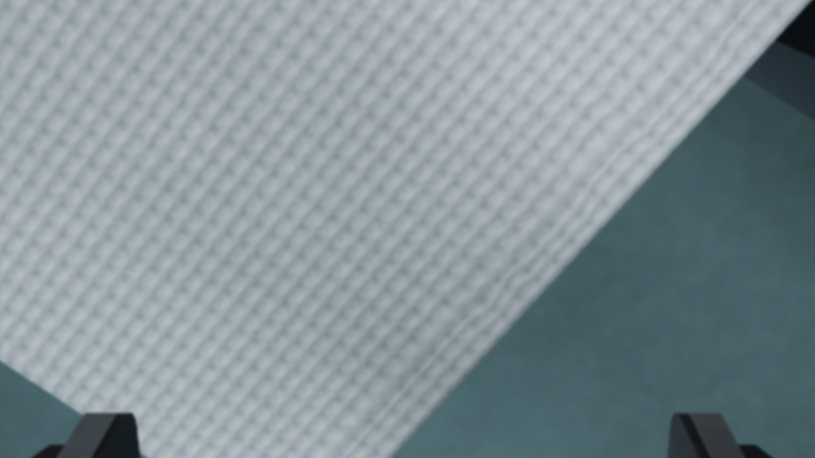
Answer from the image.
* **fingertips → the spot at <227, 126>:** 11.2 in
